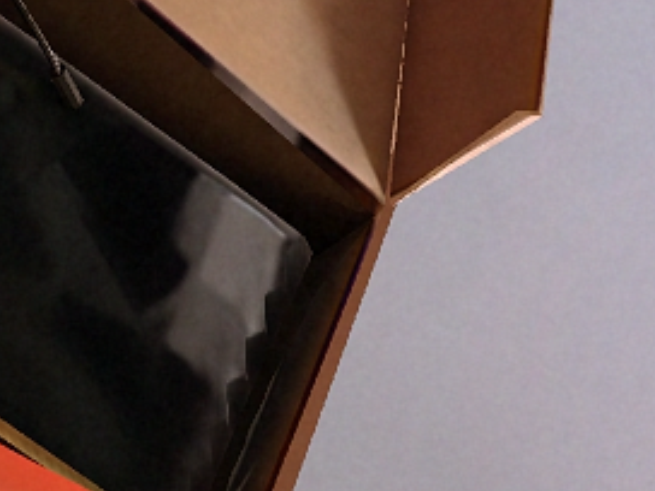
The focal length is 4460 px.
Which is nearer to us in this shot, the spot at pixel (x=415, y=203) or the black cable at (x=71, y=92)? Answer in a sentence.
The black cable at (x=71, y=92) sits closer.

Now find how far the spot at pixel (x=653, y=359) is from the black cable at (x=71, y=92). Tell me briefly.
~1.31 m

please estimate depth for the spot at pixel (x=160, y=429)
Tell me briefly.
Depth: 2.07 m.

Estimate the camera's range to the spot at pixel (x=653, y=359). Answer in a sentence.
It's about 3.35 m away.

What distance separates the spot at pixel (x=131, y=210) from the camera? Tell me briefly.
2.11 m from the camera.

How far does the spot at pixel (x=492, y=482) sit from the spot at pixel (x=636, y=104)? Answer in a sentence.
It's about 0.38 m.

